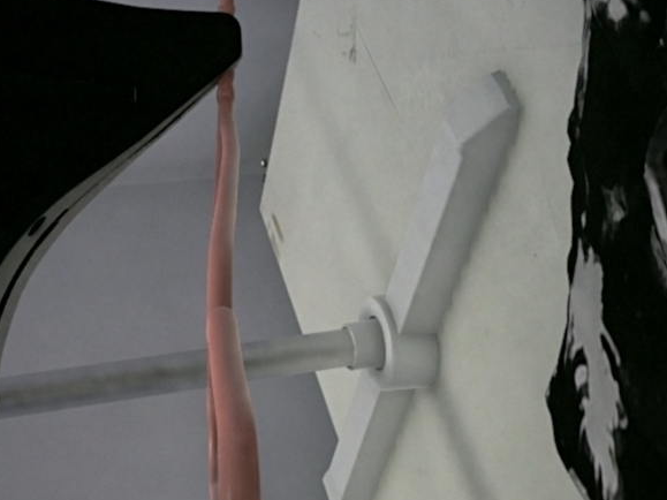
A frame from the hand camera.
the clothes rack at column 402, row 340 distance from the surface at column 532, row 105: 0.175 metres
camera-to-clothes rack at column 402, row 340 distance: 0.652 metres
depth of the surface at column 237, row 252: 0.968 metres
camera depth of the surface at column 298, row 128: 0.866 metres
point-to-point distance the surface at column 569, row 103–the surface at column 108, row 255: 0.528 metres
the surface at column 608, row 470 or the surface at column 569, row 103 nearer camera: the surface at column 608, row 470
